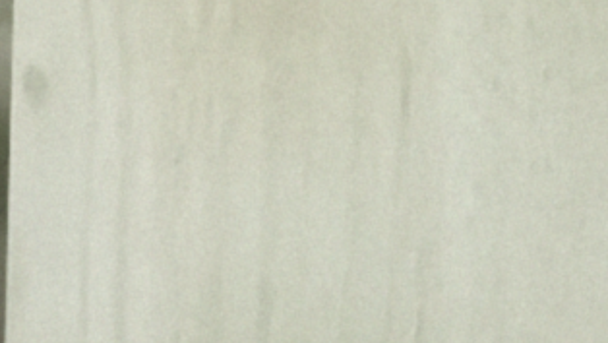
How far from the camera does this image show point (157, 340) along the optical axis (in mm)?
160

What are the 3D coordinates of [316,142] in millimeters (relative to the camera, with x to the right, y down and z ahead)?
(2, -6, 172)

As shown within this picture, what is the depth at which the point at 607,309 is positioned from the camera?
0.569ft

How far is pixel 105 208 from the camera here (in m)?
0.16

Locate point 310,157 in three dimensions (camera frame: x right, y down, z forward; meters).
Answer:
(0.001, -0.003, 0.172)

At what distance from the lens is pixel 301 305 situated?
0.17 metres

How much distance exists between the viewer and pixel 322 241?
6.63 inches

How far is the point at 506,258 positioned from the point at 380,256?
0.03 m

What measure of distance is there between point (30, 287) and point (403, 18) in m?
0.10

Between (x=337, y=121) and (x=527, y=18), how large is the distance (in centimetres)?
4.8

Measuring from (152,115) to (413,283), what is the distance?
0.217 feet

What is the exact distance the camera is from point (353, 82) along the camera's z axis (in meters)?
0.18

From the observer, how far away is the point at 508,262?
17.3 centimetres

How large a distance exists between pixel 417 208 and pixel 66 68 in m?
0.08

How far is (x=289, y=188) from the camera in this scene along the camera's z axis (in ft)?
0.56

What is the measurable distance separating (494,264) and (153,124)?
7.8cm

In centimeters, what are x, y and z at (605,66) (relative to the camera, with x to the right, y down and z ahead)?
(6.4, -2.2, 18.4)

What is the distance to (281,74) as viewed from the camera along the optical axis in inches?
6.87
